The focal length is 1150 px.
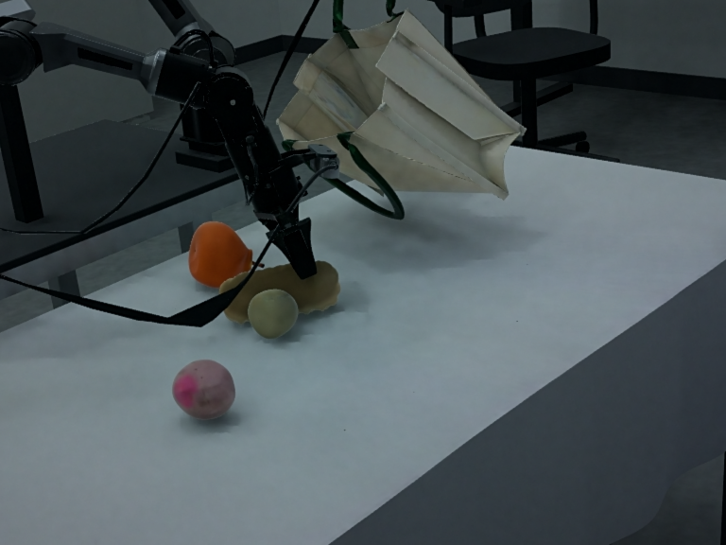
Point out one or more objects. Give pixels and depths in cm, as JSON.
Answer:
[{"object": "orange", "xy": [223, 263], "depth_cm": 149.6}, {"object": "peach", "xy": [207, 393], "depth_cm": 117.2}, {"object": "beige bag", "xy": [426, 84], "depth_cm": 150.3}]

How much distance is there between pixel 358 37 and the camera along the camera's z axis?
161.9cm

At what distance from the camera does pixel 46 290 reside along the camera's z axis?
139.0cm

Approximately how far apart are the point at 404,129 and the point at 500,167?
0.493 ft

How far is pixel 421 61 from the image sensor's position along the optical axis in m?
1.504

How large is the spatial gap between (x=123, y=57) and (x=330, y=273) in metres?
0.360

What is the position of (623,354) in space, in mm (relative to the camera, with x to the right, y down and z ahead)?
(299, 94, 1326)

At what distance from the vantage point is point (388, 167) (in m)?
1.604

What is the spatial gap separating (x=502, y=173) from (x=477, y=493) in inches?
20.26

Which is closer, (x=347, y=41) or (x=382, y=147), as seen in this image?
(x=382, y=147)

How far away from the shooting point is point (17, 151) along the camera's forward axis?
1.569m

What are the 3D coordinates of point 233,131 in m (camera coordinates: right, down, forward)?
(-0.152, -0.165, 1.344)

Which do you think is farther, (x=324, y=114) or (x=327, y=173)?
(x=324, y=114)

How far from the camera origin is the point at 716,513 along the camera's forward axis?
221.5 cm

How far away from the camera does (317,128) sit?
5.569 feet

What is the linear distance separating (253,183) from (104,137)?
71.2 cm

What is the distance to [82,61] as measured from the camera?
1.310 m

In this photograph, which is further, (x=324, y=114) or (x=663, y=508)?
(x=663, y=508)
